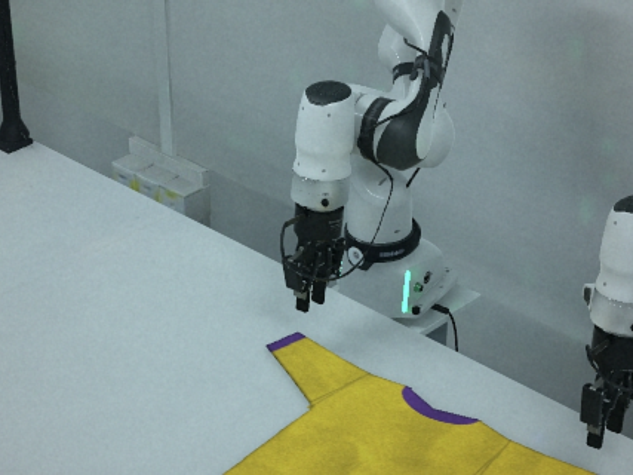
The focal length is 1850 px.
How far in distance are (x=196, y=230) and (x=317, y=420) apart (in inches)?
23.88

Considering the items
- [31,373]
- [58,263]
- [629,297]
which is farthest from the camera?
[58,263]

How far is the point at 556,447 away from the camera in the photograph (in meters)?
2.66

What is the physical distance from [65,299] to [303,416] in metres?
0.52

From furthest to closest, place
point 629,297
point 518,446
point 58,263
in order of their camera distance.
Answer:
point 58,263
point 518,446
point 629,297

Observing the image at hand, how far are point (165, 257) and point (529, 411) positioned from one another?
2.394 feet

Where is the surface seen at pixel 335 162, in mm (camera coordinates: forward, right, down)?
(2748, 29, -111)

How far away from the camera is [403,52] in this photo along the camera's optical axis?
300.5 cm

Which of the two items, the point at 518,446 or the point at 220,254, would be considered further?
the point at 220,254

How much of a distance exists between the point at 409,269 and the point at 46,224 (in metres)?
0.64

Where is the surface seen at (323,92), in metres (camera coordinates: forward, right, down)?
(2.730, 0.011, -0.214)

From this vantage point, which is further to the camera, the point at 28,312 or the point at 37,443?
the point at 28,312

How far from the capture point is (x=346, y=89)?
2738mm

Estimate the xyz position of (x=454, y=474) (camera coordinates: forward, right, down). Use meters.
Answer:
(2.598, 0.194, 0.333)

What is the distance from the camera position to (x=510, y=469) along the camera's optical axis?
2.61 m

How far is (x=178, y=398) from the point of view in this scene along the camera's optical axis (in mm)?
2770

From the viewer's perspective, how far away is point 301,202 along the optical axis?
277.6 cm

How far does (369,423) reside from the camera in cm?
270.3

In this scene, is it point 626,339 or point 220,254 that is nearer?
point 626,339

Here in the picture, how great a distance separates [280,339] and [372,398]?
214mm

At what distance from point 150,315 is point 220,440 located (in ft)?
1.18

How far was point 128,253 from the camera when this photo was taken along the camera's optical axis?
3.14 metres

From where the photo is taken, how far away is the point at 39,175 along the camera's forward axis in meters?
3.38
